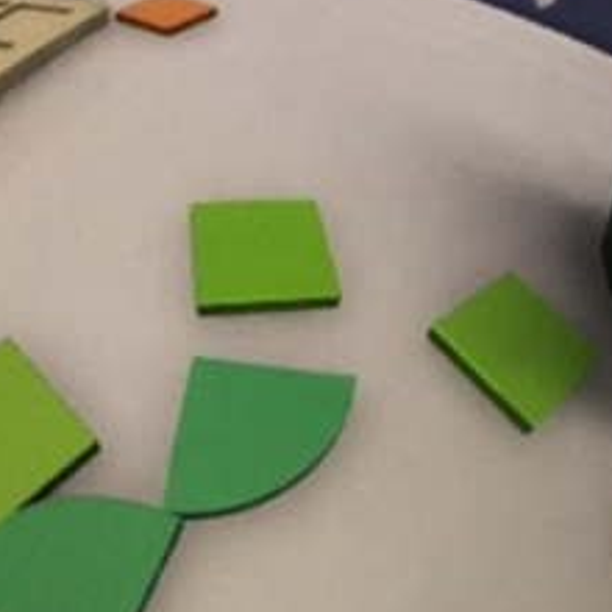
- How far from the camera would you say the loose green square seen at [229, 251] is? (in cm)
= 9.9
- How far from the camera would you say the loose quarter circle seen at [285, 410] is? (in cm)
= 8.0
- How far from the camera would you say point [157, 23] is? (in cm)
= 15.9
